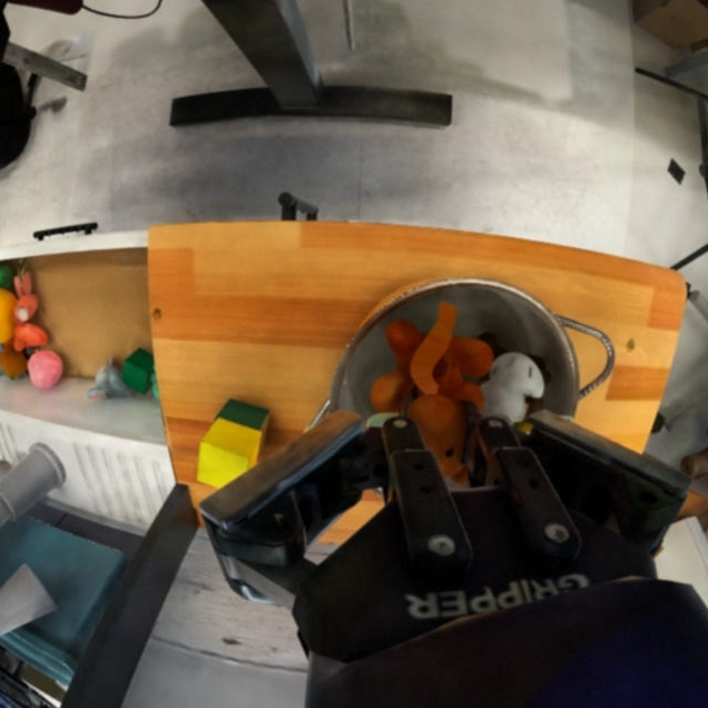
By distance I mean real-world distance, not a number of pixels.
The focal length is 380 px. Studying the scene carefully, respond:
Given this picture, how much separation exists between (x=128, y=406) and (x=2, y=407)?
0.159 meters

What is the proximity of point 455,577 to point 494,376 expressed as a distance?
131 millimetres

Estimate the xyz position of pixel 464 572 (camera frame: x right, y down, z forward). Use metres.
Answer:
(0.021, 0.042, 0.061)

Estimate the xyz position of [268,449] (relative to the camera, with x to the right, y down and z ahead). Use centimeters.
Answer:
(-6.1, 6.7, 25.6)

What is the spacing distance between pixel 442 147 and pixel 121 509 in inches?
31.89

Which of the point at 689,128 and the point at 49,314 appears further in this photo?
the point at 689,128

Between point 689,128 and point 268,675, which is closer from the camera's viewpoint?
point 268,675

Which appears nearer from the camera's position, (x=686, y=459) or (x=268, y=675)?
(x=268, y=675)

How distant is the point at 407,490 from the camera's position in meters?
0.082

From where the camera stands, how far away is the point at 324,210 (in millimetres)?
741

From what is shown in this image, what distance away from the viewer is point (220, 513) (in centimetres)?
7.3

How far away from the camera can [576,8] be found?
0.528 metres

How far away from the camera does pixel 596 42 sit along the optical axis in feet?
1.828

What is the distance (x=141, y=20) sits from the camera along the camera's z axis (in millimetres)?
576

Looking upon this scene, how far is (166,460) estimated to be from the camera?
0.266 meters

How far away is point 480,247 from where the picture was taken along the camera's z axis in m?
0.209

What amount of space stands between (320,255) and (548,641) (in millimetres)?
210
